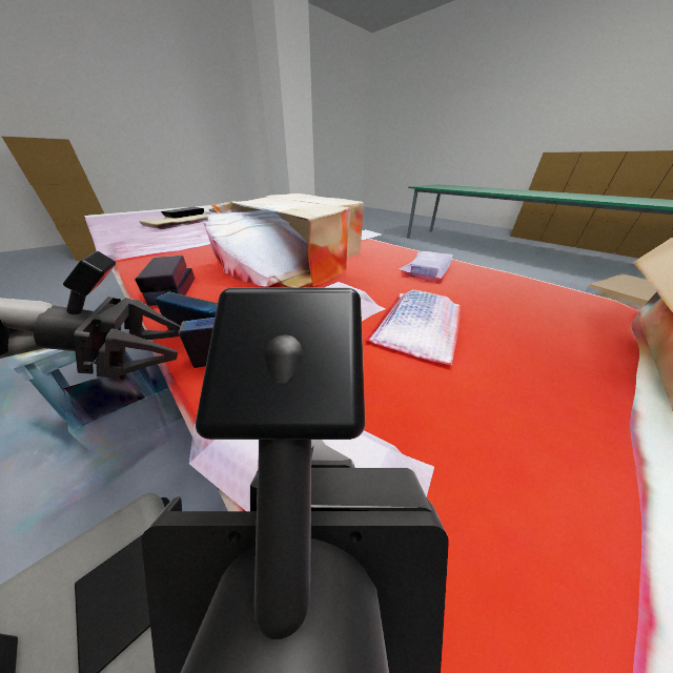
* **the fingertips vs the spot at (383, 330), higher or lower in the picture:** Lower.
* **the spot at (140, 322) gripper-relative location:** 11 inches to the left; 3 inches up; 8 inches forward.
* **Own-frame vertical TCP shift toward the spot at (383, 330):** Up.
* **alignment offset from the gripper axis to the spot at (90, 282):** 11 inches to the left; 5 inches up.
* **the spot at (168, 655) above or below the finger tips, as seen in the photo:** Below.
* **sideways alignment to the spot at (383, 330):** 4 inches to the right.
